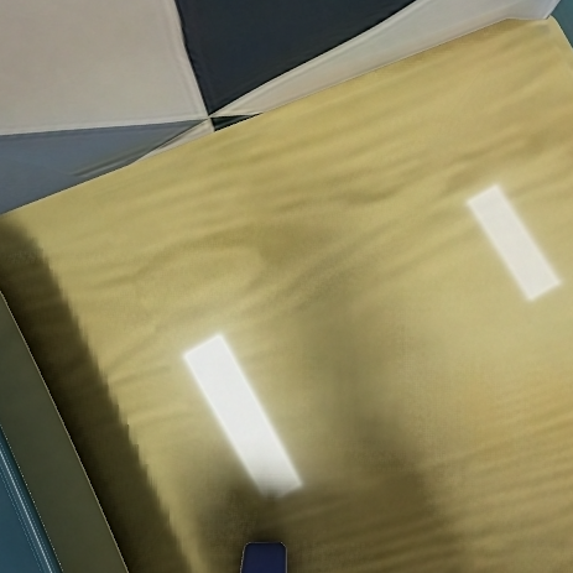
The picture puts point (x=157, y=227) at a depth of 21.0 centimetres.
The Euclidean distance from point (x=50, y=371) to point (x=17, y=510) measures 8.1 centimetres.
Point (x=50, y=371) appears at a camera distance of 20.1 centimetres.
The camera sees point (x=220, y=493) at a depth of 19.3 centimetres.
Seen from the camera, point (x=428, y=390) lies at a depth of 19.8 centimetres.
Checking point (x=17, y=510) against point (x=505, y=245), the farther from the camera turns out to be point (x=505, y=245).
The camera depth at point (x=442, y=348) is 20.1 centimetres.
